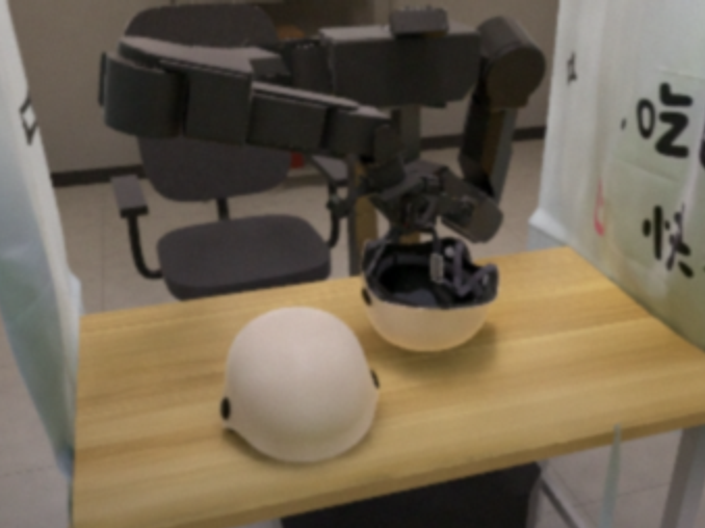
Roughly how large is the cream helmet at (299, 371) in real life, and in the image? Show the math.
Real size ≈ 22.0 cm
Edges: (299, 307), (299, 460)
Size in pixels = 460 - 307 = 153 px
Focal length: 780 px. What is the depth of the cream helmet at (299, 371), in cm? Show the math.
Distance = focal length * real size / size in pixels = 780 * 22.0 / 153 = 112.2 cm
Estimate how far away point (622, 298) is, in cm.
149.2
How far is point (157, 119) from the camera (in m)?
0.991
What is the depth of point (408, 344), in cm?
125.2
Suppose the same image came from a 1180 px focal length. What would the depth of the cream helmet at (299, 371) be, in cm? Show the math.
Distance = focal length * real size / size in pixels = 1180 * 22.0 / 153 = 169.7 cm
